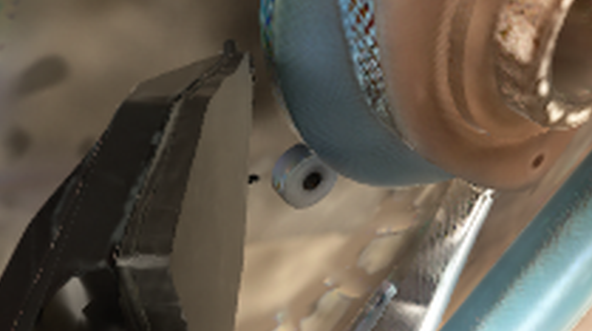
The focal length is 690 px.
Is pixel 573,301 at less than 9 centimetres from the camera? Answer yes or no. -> No.
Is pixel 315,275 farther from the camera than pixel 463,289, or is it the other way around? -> Pixel 463,289.
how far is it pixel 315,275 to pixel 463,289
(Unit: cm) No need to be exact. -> 8 centimetres.
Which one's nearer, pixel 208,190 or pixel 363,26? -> Pixel 208,190.
